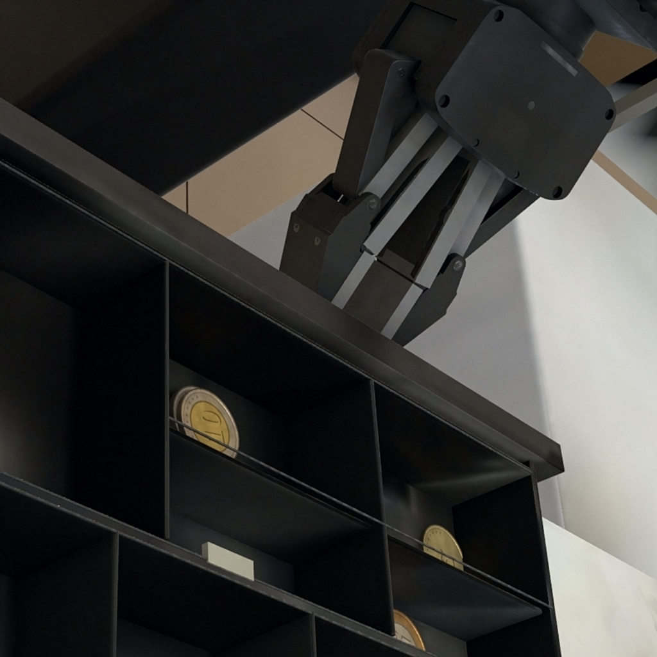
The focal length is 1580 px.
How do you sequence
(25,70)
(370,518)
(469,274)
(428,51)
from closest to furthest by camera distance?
1. (370,518)
2. (428,51)
3. (25,70)
4. (469,274)

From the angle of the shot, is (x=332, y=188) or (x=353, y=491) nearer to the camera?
(x=353, y=491)

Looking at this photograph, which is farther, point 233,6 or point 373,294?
point 233,6

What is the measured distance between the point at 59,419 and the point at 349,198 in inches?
5.83

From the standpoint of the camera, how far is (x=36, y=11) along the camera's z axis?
3.959ft

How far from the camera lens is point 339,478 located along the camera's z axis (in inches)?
20.66

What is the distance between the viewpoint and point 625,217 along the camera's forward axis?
161.4cm

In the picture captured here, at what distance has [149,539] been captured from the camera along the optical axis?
1.366 ft

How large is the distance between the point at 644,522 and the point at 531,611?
81.2cm

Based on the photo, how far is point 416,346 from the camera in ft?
4.67

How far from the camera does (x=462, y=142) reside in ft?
1.81

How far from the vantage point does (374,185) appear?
55.6cm

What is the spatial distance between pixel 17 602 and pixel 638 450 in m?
1.04

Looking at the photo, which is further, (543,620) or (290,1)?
(290,1)

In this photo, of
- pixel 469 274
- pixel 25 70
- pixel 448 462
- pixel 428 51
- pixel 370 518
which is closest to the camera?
pixel 370 518

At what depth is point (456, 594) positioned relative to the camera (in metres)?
0.55

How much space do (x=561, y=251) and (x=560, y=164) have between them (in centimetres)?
88.6

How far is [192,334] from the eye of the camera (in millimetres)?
506

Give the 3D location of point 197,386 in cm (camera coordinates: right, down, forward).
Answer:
(-4.3, 1.9, 52.2)

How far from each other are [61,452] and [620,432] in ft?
3.24

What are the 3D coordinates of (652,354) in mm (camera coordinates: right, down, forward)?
(312, 25, 1519)

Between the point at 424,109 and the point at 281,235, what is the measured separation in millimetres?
1077

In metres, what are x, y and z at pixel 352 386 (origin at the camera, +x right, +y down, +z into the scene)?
(0.008, 0.020, 0.537)
